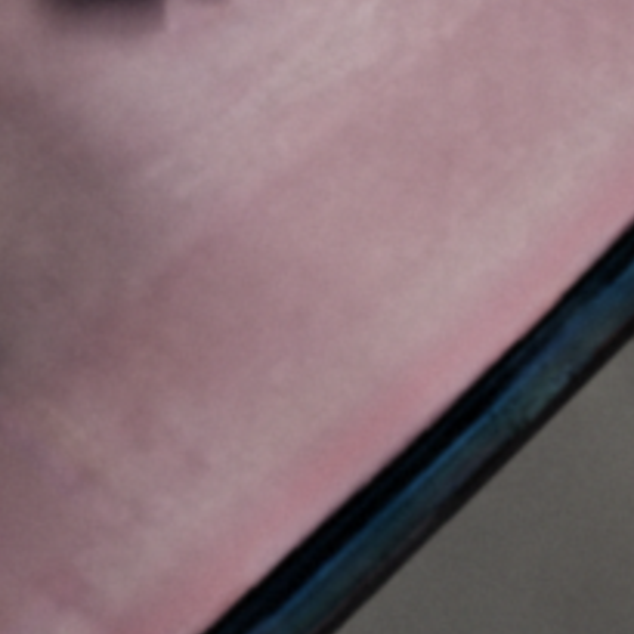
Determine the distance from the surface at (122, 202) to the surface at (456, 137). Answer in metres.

Approximately 0.2 metres

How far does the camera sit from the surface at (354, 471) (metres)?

Approximately 1.3 metres

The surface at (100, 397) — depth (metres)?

Approximately 1.3 metres

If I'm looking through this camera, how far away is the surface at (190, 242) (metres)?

Approximately 1.4 metres

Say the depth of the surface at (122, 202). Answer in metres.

Approximately 1.4 metres

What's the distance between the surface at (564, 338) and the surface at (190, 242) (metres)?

Approximately 0.2 metres

